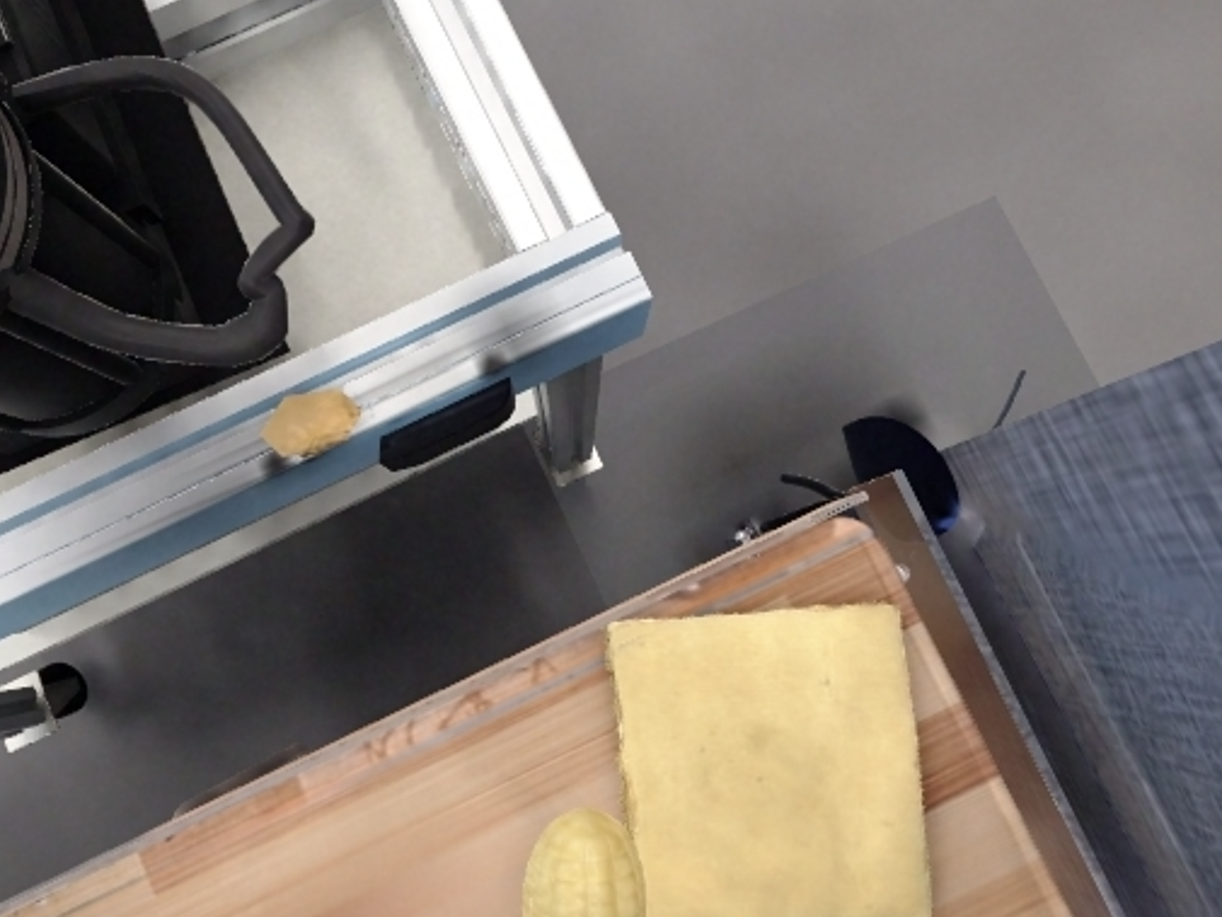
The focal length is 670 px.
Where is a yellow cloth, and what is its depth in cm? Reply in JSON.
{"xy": [763, 821], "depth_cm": 23.8}
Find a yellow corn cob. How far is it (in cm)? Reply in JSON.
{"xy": [606, 872], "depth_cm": 16.3}
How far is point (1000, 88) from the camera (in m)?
0.838
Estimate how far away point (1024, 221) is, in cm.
82.1
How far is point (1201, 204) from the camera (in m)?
0.824
